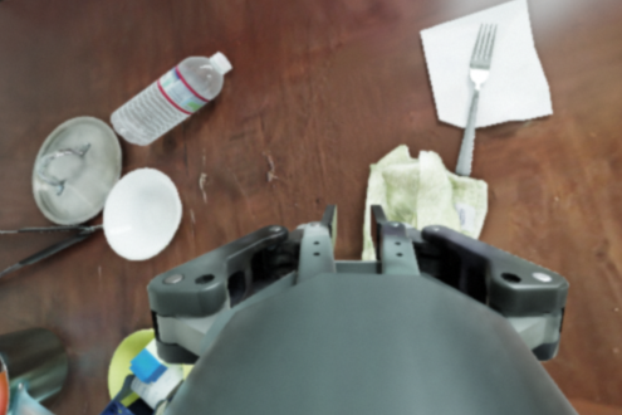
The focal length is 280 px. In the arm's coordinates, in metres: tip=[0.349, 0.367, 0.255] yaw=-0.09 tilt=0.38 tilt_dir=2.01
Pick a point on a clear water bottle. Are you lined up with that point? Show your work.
Clear water bottle: pixel (199, 76)
Where the gripper would land: (378, 217)
Gap right in the image ≈ -0.256 m
Gap up in the image ≈ 0.203 m
Image right, in the arm's axes = (cos(yaw), sin(yaw)) = (cos(-0.09), sin(-0.09)) = (0.996, -0.090)
Image up, in the arm's axes = (-sin(yaw), cos(yaw)) = (0.090, 0.996)
Move = gap right * image right + gap up * image up = -0.256 * (0.996, -0.090) + 0.203 * (0.090, 0.996) = (-0.237, 0.225) m
New position = tip + move = (0.349, 0.367) + (-0.237, 0.225) = (0.112, 0.592) m
Length of the move = sqrt((-0.237)^2 + 0.225^2) = 0.327 m
Lined up (within 0.02 m)? 0.327 >= 0.02, so no
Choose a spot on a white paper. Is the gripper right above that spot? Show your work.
White paper: pixel (499, 102)
Where the gripper would land: (378, 217)
Gap right in the image ≈ 0.159 m
Gap up in the image ≈ 0.151 m
Image right, in the arm's axes = (cos(yaw), sin(yaw)) = (cos(-0.09), sin(-0.09)) = (0.996, -0.090)
Image up, in the arm's axes = (-sin(yaw), cos(yaw)) = (0.090, 0.996)
Move = gap right * image right + gap up * image up = 0.159 * (0.996, -0.090) + 0.151 * (0.090, 0.996) = (0.172, 0.136) m
New position = tip + move = (0.349, 0.367) + (0.172, 0.136) = (0.521, 0.503) m
Length of the move = sqrt(0.172^2 + 0.136^2) = 0.219 m
Lined up (within 0.02 m)? 0.219 >= 0.02, so no
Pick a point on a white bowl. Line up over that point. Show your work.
White bowl: pixel (137, 208)
Where the gripper would land: (378, 217)
Gap right in the image ≈ -0.398 m
Gap up in the image ≈ 0.012 m
Image right, in the arm's axes = (cos(yaw), sin(yaw)) = (cos(-0.09), sin(-0.09)) = (0.996, -0.090)
Image up, in the arm's axes = (-sin(yaw), cos(yaw)) = (0.090, 0.996)
Move = gap right * image right + gap up * image up = -0.398 * (0.996, -0.090) + 0.012 * (0.090, 0.996) = (-0.395, 0.048) m
New position = tip + move = (0.349, 0.367) + (-0.395, 0.048) = (-0.046, 0.415) m
Length of the move = sqrt((-0.395)^2 + 0.048^2) = 0.398 m
Lined up before moving (within 0.02 m)? 0.398 >= 0.02, so no
